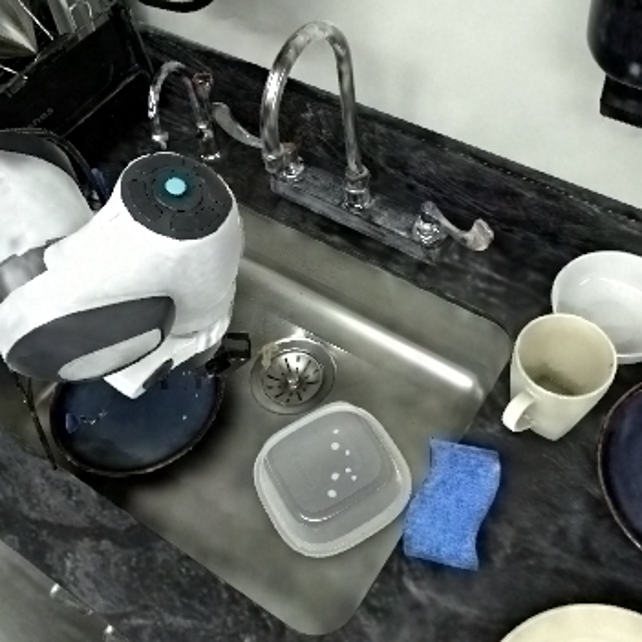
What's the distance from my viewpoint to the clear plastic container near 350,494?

78 centimeters.

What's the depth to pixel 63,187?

49 centimeters.

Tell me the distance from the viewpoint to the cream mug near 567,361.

69 centimeters.

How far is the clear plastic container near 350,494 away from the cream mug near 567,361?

28 centimeters.

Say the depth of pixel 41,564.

69 centimeters.

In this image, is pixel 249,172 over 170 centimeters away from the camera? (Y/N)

N.

